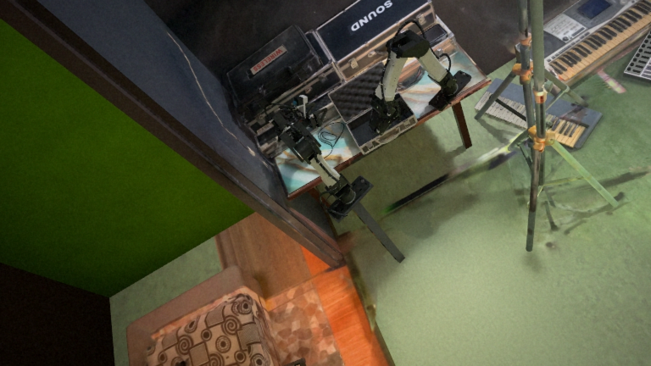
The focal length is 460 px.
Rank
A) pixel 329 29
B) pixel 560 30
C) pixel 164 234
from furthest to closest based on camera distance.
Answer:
pixel 164 234 → pixel 560 30 → pixel 329 29

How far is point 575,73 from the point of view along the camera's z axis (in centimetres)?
249.2

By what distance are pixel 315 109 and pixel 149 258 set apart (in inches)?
66.58

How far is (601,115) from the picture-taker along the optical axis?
242.1cm

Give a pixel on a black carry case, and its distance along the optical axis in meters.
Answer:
[282, 70], 1.978 meters

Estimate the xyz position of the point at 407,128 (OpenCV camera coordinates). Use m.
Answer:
(0.342, -0.229, 1.940)

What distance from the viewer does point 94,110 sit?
2074 mm

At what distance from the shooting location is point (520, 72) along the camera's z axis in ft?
6.869

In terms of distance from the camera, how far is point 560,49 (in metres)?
2.569

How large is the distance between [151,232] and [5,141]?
1.012 m

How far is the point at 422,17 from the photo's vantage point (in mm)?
1963

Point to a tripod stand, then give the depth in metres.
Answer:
(525, 77), 2.033 metres

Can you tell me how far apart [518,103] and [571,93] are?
0.318 meters

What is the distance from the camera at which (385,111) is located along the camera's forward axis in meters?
1.725

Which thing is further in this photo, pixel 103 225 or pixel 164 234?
pixel 164 234

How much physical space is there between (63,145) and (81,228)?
25.62 inches

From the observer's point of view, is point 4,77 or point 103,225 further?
point 103,225

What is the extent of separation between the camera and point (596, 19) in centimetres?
255.9

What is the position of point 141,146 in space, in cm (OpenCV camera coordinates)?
(-91.8, -18.4, 232.1)
